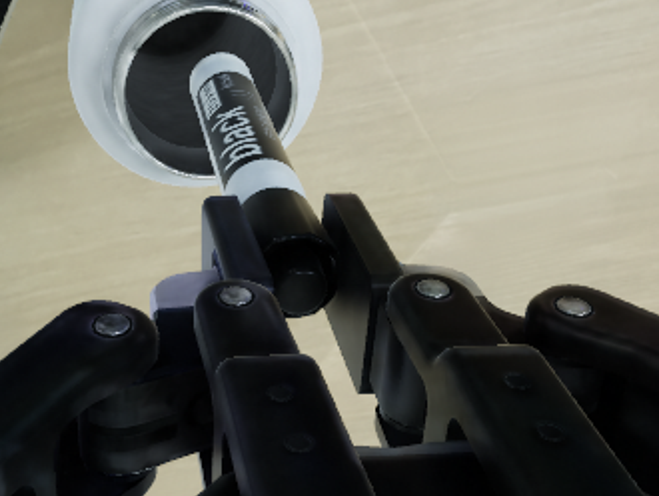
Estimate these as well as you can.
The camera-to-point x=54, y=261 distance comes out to 537 mm.
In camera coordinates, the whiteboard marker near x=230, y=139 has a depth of 203 mm.
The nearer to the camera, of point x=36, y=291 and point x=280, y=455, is point x=280, y=455.
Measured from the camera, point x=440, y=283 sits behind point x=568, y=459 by 40 mm.
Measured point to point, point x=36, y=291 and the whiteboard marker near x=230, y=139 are 380 mm apart.
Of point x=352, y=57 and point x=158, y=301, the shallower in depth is point x=158, y=301.
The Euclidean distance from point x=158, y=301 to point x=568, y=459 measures 65 mm.
